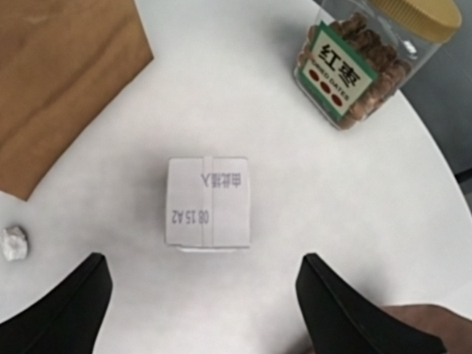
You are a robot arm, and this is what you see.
the point at (367, 153) left or right of hand = right
gripper translation to the clear jar (cm; positive means right and down and forward) = (12, -13, 7)
gripper line to the point at (367, 153), vertical (wrist cam) (cm; positive means down) = -1
side offset from the gripper to the point at (264, 238) (cm; positive means right) = 5
forward reach from the jaw tips to the point at (367, 153) (cm) = 14
